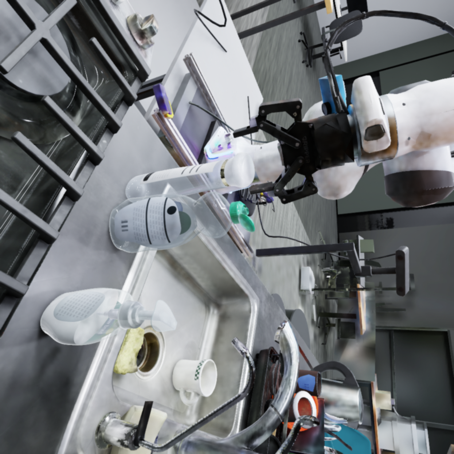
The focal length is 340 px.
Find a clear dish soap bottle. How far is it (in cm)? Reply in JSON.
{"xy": [163, 217], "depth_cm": 48.4}
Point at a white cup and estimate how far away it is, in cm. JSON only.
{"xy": [194, 381], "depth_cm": 81.0}
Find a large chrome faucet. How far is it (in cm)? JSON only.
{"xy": [250, 442], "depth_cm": 59.0}
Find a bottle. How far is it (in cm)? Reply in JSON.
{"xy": [169, 182], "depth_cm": 53.3}
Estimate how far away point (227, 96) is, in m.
1.271
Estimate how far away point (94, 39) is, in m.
0.407
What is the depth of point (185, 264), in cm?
89.9
